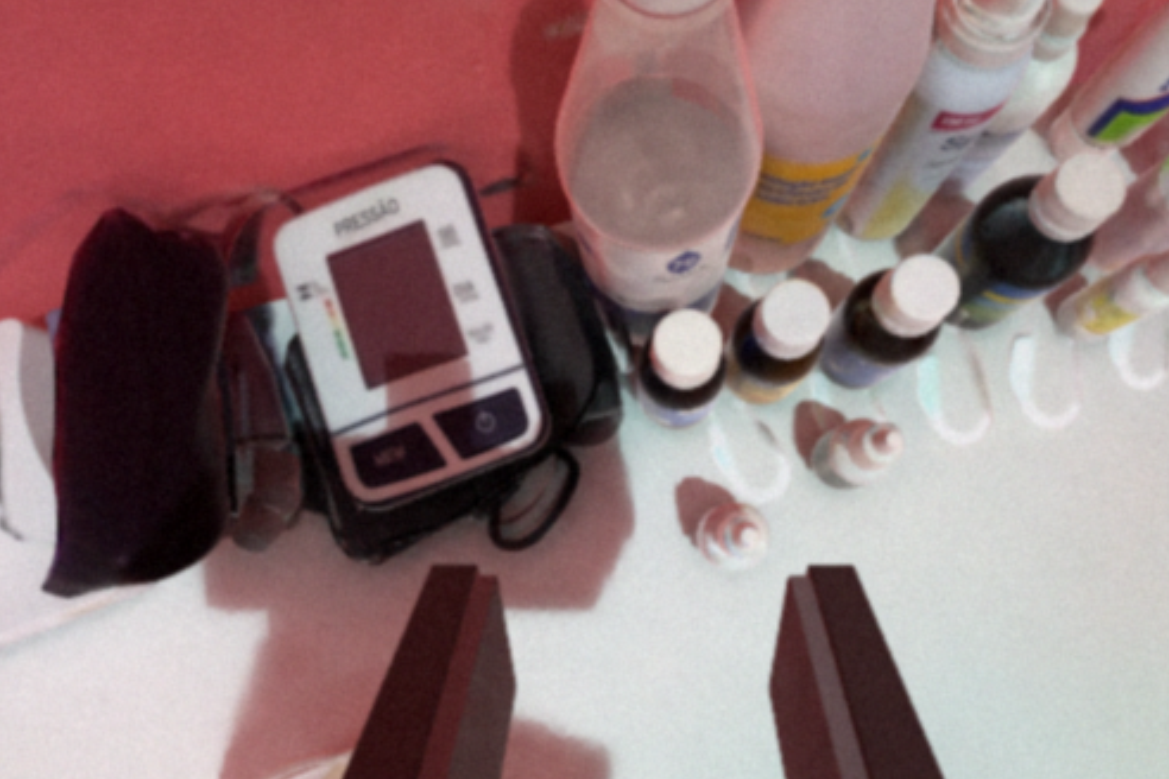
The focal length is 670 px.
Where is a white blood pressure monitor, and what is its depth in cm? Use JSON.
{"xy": [362, 267], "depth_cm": 28.8}
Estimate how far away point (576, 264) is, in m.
0.306
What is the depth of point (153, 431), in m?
0.235
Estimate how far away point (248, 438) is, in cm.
29.8
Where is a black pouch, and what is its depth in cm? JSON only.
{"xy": [112, 355], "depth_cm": 24.0}
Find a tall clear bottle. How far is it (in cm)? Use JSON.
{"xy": [642, 179], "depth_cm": 19.1}
